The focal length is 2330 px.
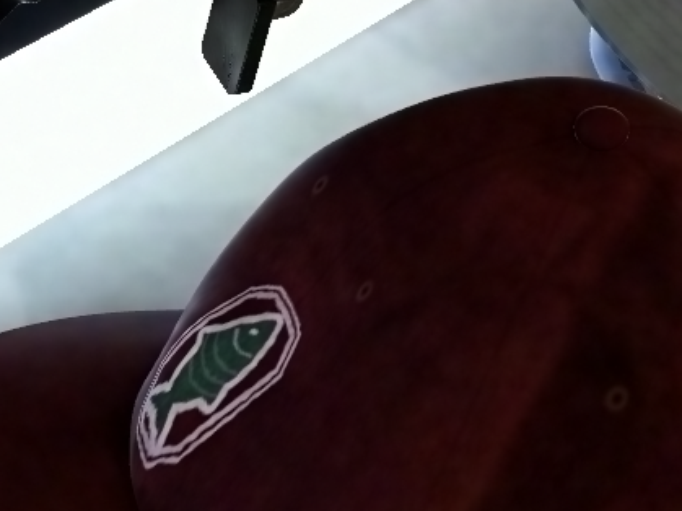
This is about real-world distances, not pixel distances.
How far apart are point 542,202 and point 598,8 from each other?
0.732 ft

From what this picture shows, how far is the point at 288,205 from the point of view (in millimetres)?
634

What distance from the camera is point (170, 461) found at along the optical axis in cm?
61.7

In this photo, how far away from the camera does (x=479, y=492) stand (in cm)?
58.0

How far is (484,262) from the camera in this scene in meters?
0.59

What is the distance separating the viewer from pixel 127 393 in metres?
0.66

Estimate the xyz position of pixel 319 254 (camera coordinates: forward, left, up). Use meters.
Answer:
(0.616, 0.006, 0.000)

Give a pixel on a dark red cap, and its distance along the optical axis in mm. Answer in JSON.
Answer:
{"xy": [575, 471], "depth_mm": 586}

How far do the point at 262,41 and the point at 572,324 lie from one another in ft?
0.46

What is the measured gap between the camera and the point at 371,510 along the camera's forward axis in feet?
1.90

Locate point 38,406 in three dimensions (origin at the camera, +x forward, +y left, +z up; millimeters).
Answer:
(657, 85, -42)

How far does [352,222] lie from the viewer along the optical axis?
24.06 inches

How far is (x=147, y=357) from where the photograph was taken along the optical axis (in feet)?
2.23
